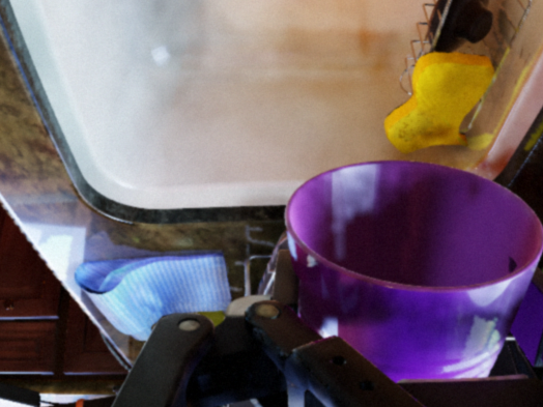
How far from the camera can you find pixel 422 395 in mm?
91

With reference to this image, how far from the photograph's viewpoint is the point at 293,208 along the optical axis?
6.06 inches

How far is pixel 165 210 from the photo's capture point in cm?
51.8

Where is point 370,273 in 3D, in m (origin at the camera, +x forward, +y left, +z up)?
(0.193, -0.038, -0.027)

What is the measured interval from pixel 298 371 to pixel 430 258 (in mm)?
106

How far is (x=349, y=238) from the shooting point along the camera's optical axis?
0.18m

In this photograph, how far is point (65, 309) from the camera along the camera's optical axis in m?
1.27

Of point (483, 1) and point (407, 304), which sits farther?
point (483, 1)

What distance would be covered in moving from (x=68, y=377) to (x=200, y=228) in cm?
88.4

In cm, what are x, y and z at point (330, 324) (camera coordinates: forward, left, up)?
(13.4, -1.6, -3.2)

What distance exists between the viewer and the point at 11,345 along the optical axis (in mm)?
1192

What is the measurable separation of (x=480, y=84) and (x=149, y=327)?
50.2 cm

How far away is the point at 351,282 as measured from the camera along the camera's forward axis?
119 millimetres

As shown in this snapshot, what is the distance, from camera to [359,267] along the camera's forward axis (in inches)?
7.50

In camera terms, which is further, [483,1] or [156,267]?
[156,267]

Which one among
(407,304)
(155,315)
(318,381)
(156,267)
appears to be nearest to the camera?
(318,381)

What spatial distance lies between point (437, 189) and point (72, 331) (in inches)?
48.37
